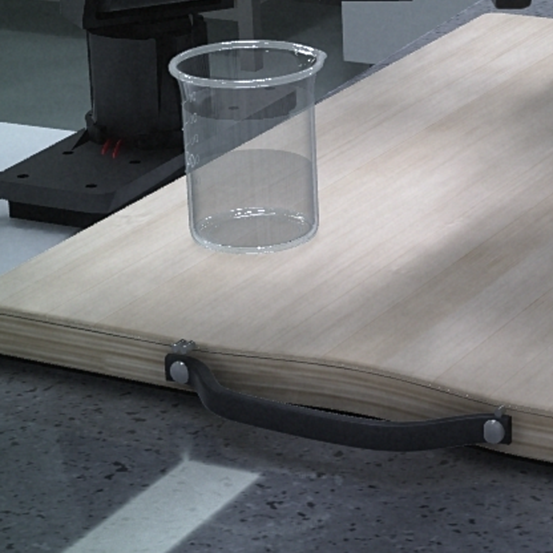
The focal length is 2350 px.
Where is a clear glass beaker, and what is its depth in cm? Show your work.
Pixel: (233, 99)
Opposite edges: (185, 146), (316, 146)
Span in pixels = 316 − 185 = 131 px
Real span ≈ 4.2 cm
Distance from the camera = focal length × real span ÷ span in pixels = 2350 × 4.2 ÷ 131 = 75.3 cm
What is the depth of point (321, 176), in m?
0.828
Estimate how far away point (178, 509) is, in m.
0.627
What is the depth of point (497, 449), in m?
0.649
